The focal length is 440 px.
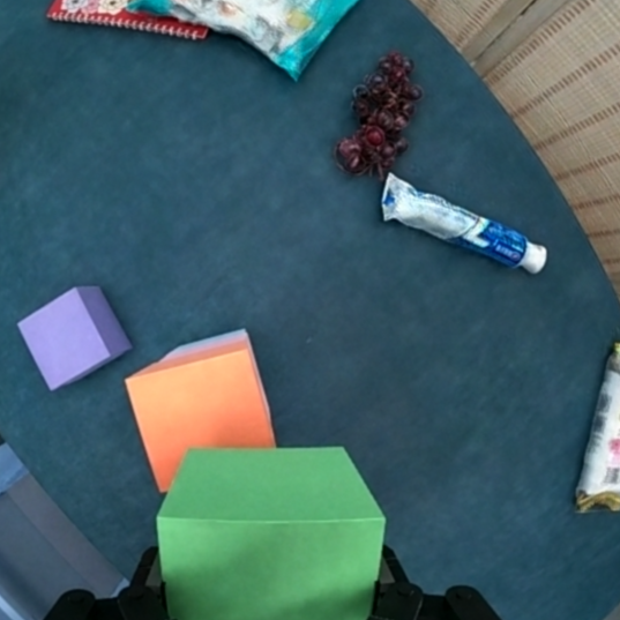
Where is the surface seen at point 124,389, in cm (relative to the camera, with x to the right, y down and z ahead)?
(-19.1, 8.2, 42.3)

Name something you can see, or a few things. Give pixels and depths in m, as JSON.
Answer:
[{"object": "purple cube", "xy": [75, 352], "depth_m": 0.350}]

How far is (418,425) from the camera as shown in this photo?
0.464m

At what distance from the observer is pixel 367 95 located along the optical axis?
1.406ft

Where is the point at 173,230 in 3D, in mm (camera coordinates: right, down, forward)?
(-136, -81, 426)

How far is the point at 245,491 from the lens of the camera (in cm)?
14.4

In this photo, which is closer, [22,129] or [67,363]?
[67,363]

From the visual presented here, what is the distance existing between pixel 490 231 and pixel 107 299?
0.398 metres

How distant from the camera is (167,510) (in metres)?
0.124

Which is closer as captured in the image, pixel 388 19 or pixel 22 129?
pixel 22 129

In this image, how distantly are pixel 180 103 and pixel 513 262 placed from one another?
1.287 feet

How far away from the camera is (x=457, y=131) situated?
0.462 meters

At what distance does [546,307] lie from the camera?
1.580 feet

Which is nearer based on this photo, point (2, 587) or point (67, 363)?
point (67, 363)

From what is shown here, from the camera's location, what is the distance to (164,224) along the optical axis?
1.394ft

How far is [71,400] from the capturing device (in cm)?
41.6

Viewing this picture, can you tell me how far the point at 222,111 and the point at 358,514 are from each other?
420 mm

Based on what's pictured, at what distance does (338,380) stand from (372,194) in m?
0.195
